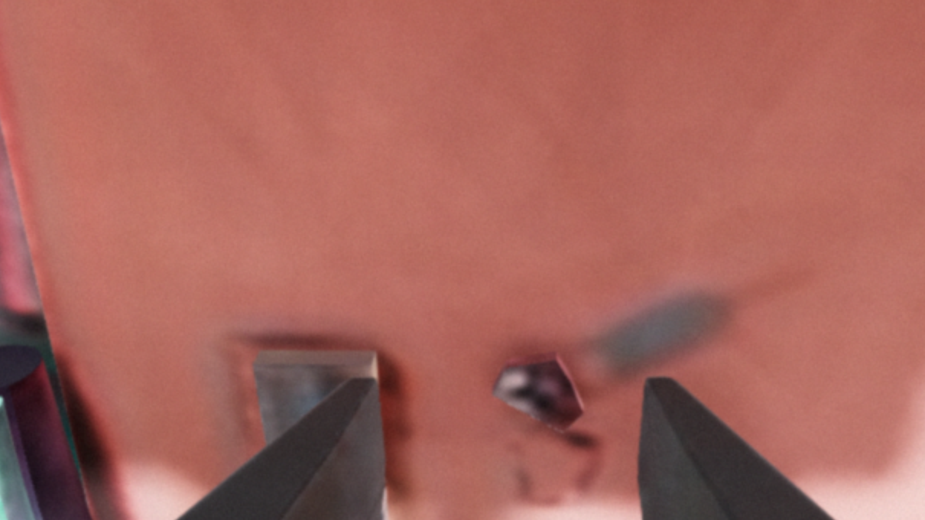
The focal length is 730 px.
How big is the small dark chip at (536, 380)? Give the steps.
Real size ≈ 1.2 cm
Endpoints: (504, 363), (582, 405)
Size in the image = √((582 − 504)² + (405 − 363)²) = 89 px
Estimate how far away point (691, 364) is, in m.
0.09
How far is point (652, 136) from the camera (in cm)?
7.9
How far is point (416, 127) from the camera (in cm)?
7.9
